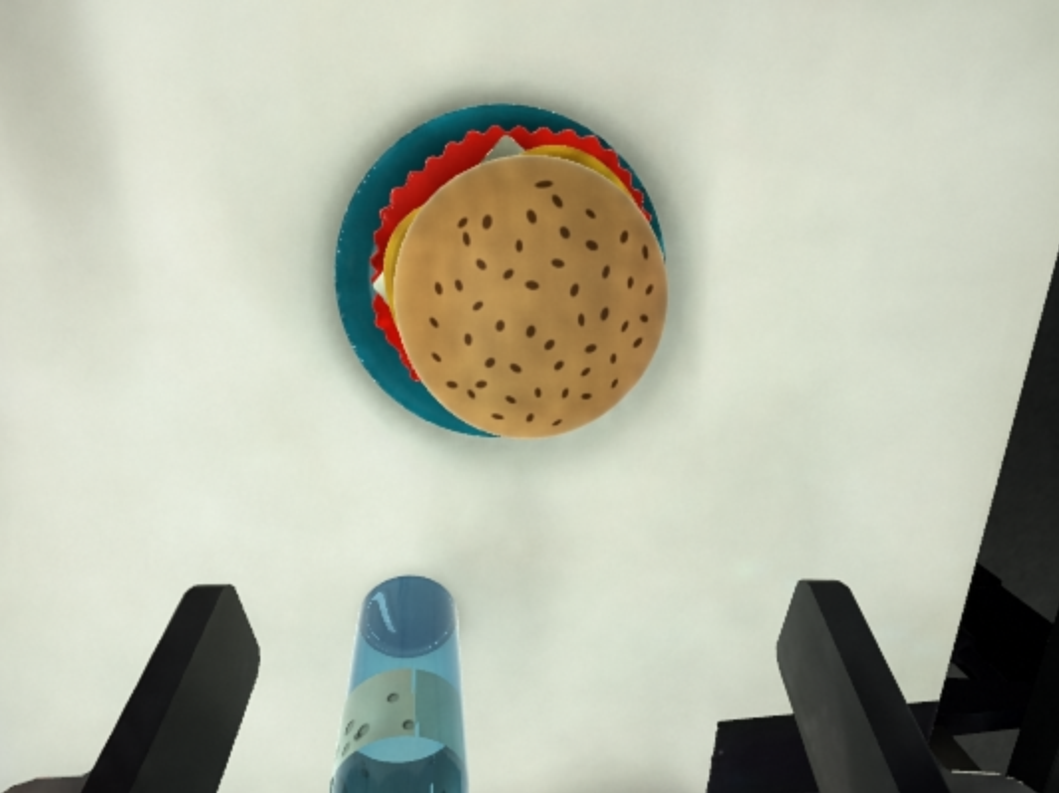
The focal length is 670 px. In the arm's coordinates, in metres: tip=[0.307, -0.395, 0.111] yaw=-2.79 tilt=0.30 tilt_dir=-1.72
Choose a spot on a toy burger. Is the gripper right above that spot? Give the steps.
Toy burger: at (535, 330)
Going straight down, the gripper lands at: (489, 432)
Offset right in the image: about 0.009 m
Offset up in the image: about 0.031 m
Image right, in the arm's axes = (cos(yaw), sin(yaw)) = (cos(-2.79), sin(-2.79)) = (-0.939, -0.344)
Image up, in the arm's axes = (-sin(yaw), cos(yaw)) = (0.344, -0.939)
Move = offset right * image right + offset up * image up = 0.009 * (-0.939, -0.344) + 0.031 * (0.344, -0.939) = (0.002, -0.032) m
Goal = tip + move = (0.307, -0.395) + (0.002, -0.032) = (0.309, -0.427) m
Distance to move = sqrt(0.002^2 + (-0.032)^2) = 0.032 m
Lined up (within 0.02 m)? 0.032 >= 0.02, so no
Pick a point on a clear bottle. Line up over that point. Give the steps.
Clear bottle: at (396, 740)
Going straight down, the gripper lands at: (489, 432)
Offset right in the image: about -0.027 m
Offset up in the image: about -0.074 m
Image right, in the arm's axes = (cos(yaw), sin(yaw)) = (cos(-2.79), sin(-2.79)) = (-0.939, -0.344)
Image up, in the arm's axes = (-sin(yaw), cos(yaw)) = (0.344, -0.939)
Move = offset right * image right + offset up * image up = -0.027 * (-0.939, -0.344) + (-0.074) * (0.344, -0.939) = (0.000, 0.079) m
Goal = tip + move = (0.307, -0.395) + (0.000, 0.079) = (0.307, -0.316) m
Distance to move = sqrt(0.000^2 + 0.079^2) = 0.079 m
Lined up already (within 0.02 m)? 0.079 >= 0.02, so no
